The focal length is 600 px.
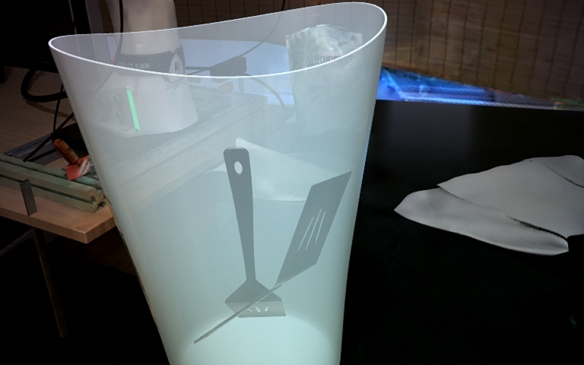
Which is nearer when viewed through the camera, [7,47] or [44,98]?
[44,98]

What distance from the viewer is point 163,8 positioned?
99.6 cm

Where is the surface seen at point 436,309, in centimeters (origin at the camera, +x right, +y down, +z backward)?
(15.9, 14.0, -65.7)

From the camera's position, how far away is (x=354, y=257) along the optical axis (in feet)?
2.484

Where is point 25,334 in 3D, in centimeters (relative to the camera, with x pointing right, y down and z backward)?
(-67.9, 38.6, -152.3)

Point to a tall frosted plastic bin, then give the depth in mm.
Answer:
(191, 127), 382 mm

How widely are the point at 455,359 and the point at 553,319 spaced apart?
129 mm

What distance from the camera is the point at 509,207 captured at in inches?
32.07

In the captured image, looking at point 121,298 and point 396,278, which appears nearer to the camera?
point 396,278

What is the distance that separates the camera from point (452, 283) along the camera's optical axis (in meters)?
0.699

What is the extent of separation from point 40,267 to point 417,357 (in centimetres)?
149.5

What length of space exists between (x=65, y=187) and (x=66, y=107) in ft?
1.736

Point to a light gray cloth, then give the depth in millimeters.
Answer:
[503,216], 803 millimeters

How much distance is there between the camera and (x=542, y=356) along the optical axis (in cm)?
58.6

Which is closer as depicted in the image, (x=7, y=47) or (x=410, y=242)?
(x=410, y=242)

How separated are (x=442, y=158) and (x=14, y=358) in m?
1.120

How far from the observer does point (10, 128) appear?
4.183 ft

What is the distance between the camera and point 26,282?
1729 millimetres

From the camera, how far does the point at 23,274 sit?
176.9 cm
